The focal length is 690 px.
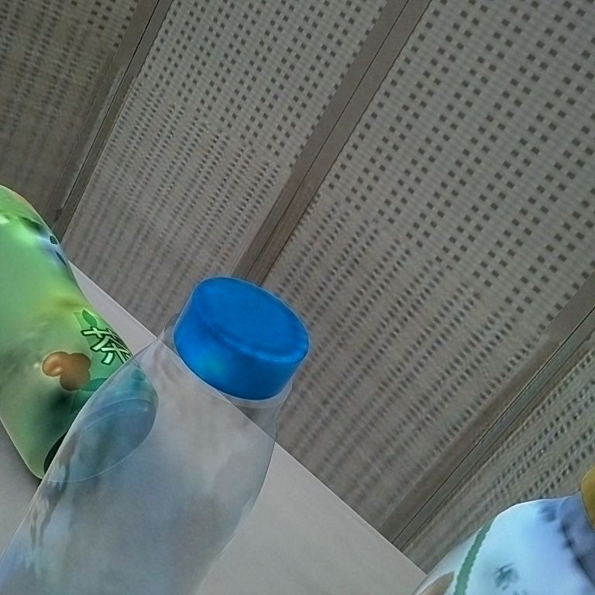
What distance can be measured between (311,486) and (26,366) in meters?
0.188

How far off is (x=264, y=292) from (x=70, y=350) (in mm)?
148

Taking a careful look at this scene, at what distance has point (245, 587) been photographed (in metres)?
0.331

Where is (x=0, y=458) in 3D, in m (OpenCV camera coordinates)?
(-0.137, 0.074, 0.319)

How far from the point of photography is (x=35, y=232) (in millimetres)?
353

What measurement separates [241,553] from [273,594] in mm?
25

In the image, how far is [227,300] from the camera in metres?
0.177

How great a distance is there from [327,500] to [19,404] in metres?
0.192

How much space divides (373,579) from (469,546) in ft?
0.788

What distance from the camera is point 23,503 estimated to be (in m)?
0.307

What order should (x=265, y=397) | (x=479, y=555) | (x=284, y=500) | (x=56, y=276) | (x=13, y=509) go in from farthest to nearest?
1. (x=284, y=500)
2. (x=56, y=276)
3. (x=13, y=509)
4. (x=265, y=397)
5. (x=479, y=555)

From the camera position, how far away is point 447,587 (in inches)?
6.08

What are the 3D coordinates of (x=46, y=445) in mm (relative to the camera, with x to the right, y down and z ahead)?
(-106, 62, 291)

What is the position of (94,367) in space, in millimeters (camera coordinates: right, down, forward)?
(-89, 31, 302)

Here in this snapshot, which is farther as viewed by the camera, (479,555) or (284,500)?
(284,500)

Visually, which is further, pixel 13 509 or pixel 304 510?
pixel 304 510

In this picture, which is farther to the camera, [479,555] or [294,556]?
[294,556]

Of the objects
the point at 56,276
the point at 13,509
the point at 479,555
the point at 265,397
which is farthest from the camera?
the point at 56,276

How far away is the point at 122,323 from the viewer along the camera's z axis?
0.445 meters

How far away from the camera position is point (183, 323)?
0.172 m

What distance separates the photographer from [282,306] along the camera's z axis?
18.9cm

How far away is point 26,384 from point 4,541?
65 millimetres

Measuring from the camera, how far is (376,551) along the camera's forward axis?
1.300ft
